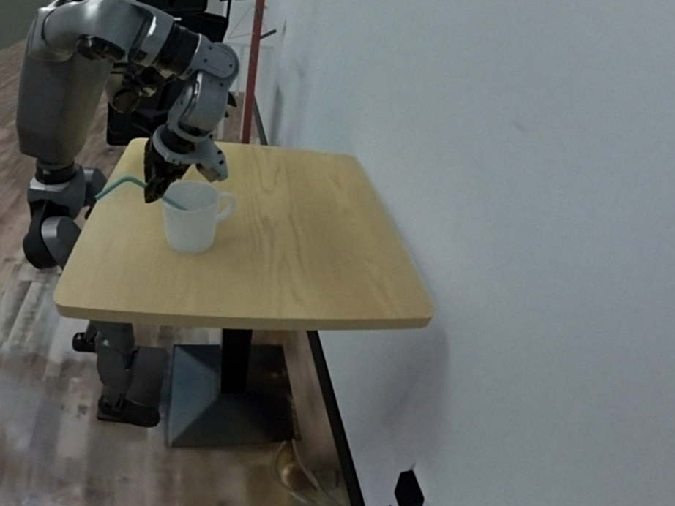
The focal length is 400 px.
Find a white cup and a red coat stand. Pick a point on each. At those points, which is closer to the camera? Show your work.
White cup: at (201, 226), depth ≈ 60.8 cm
Red coat stand: at (252, 75), depth ≈ 167.5 cm
Comparison: 60.8 < 167.5
Answer: white cup
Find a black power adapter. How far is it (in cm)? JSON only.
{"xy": [410, 499], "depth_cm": 58.9}
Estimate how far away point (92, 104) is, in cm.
64.6
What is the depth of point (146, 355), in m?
1.25
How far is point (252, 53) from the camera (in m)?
1.61
